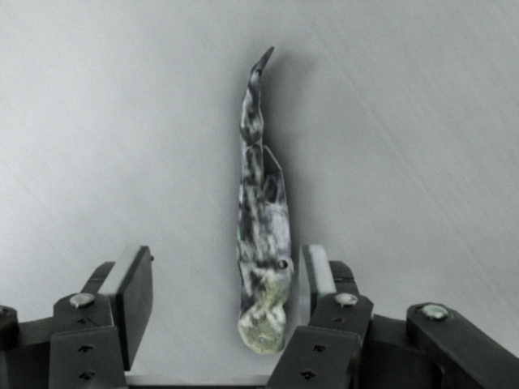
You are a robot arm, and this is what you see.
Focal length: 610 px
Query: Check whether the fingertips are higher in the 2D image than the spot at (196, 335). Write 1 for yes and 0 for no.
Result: 1.
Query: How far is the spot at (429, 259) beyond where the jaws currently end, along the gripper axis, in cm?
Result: About 5.2 cm.
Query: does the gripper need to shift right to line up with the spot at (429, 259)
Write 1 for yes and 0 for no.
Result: 1
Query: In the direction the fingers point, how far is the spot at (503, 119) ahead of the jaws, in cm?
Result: About 5.1 cm.
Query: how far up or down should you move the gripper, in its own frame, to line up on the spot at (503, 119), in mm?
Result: 38 mm up.
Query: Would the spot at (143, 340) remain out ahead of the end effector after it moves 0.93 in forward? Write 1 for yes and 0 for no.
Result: 1
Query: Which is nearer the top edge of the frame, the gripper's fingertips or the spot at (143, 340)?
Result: The gripper's fingertips.
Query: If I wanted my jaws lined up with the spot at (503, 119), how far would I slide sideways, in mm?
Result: 99 mm to the right.
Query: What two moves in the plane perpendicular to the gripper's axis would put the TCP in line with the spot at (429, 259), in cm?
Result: 7.7 cm to the right, 1.7 cm down.
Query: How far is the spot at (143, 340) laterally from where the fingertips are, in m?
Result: 0.038 m to the left.
